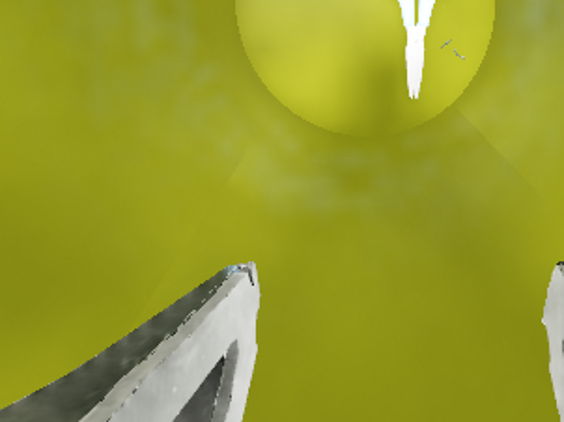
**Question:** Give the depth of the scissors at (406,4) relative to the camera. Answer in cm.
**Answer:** The camera depth at the scissors at (406,4) is 32.2 cm.

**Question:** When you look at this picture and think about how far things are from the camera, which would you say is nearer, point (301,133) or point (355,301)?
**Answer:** Of the two, point (301,133) and point (355,301), the one nearest the camera is point (355,301).

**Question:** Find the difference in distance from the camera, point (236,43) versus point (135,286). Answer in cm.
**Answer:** The camera's distance to point (236,43) is greater than its distance to point (135,286) by 16.6 cm.

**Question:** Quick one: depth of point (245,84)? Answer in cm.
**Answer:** The distance from the camera to point (245,84) is 34.5 cm.

